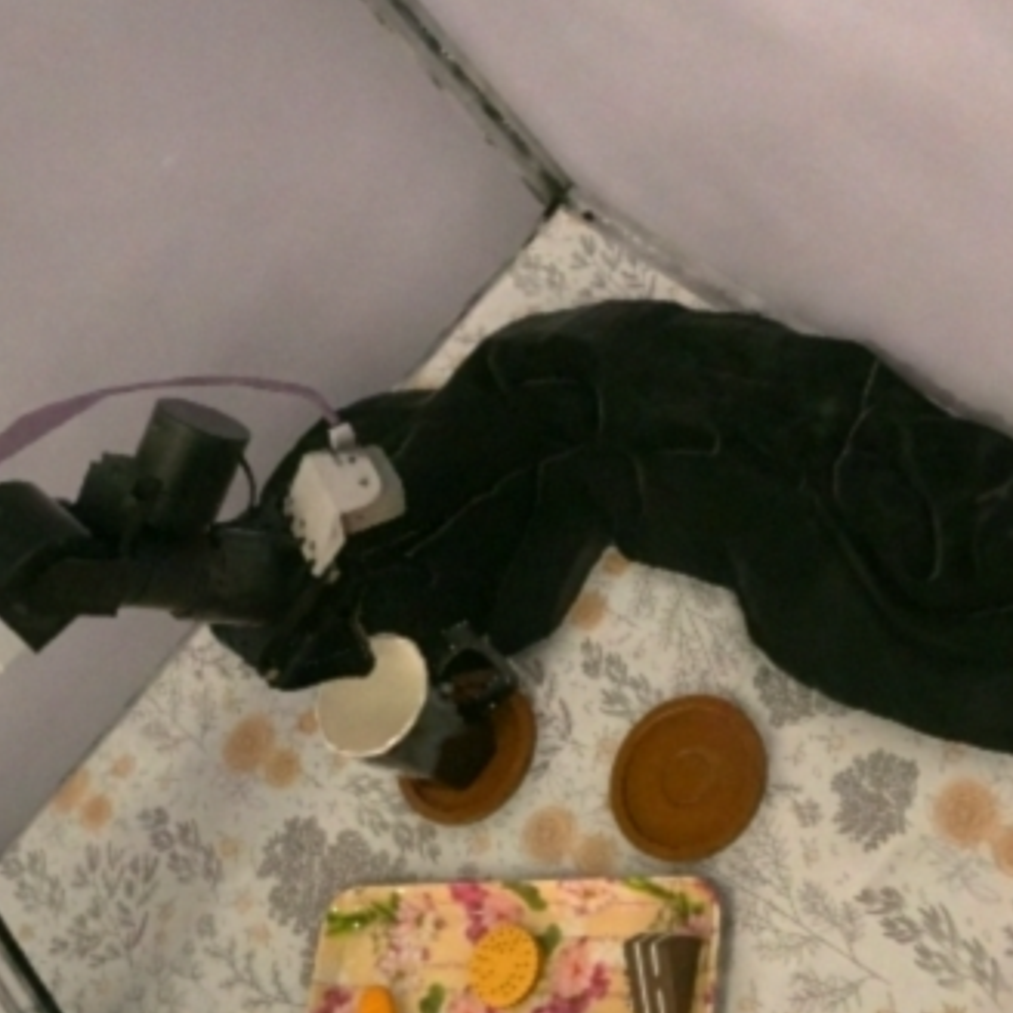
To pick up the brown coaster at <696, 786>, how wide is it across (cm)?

11.2

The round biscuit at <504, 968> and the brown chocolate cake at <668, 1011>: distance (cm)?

12.8

